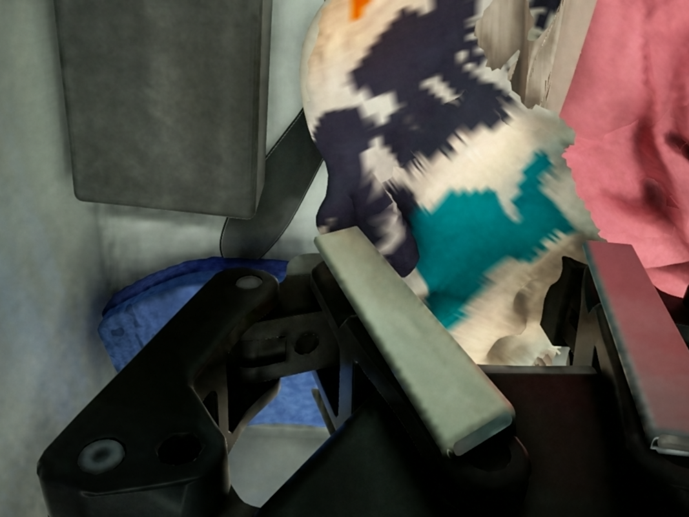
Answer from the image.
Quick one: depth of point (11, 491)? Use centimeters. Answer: 15.7 cm
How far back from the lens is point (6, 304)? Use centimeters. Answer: 14.7 cm
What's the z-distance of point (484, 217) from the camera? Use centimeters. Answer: 13.7 cm
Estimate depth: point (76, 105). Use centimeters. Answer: 15.8 cm
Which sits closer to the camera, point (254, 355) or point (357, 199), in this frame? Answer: point (254, 355)
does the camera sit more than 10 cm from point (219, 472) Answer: no
